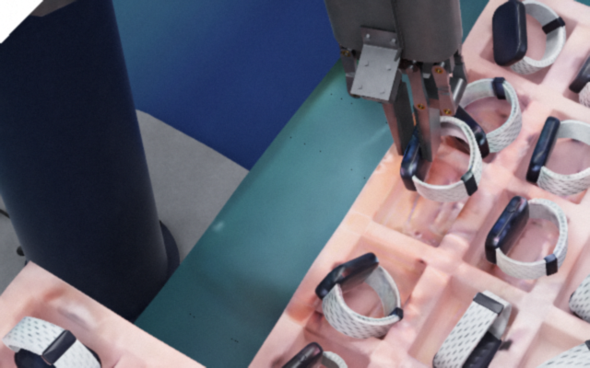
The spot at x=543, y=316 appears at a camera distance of 39.3in.
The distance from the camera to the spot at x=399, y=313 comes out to 39.2in.
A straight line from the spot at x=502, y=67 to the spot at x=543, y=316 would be 9.8in long.
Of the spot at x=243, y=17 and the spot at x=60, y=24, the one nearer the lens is the spot at x=60, y=24.
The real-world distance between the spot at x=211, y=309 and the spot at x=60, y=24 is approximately 15.1in.
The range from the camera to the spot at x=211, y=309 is 41.5in.
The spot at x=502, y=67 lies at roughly 45.5in from the camera.
